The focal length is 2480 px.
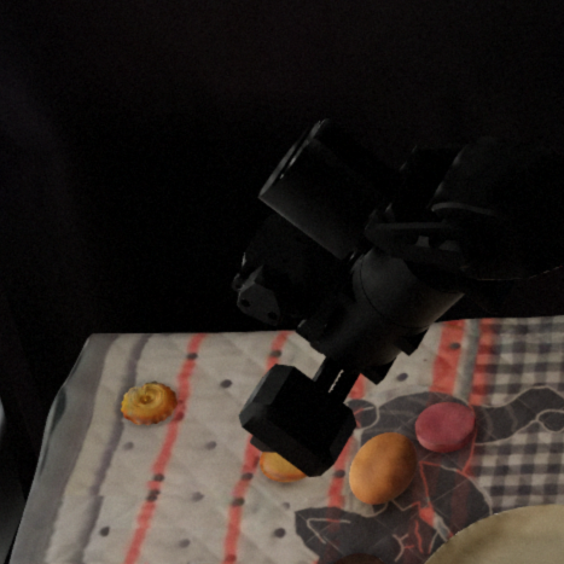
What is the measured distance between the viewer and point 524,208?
134.5 centimetres

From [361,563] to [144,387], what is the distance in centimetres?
26.2

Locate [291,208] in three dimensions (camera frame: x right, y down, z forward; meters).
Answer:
(0.006, -0.042, 1.416)

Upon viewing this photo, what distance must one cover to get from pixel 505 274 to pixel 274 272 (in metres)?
0.16

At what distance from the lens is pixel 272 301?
145.8 centimetres

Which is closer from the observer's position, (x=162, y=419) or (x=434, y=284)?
(x=434, y=284)

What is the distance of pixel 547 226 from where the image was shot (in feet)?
4.42

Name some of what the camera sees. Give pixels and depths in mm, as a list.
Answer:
- golden swirled cookie (158, 402): 1896 mm
- pink round cookie (442, 429): 1831 mm

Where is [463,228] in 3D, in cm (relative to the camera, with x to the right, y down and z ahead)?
(9.9, -2.9, 135.4)

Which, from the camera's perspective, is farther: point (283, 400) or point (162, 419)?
point (162, 419)

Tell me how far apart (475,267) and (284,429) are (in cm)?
16.4

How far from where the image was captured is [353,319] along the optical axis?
1.46 metres

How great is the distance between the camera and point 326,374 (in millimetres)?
1487

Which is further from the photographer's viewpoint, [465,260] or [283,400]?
[283,400]

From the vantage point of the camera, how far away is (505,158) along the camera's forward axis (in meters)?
1.38

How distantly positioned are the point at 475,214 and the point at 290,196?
0.387ft

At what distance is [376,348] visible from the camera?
1.47m

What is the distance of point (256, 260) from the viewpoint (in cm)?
147.7
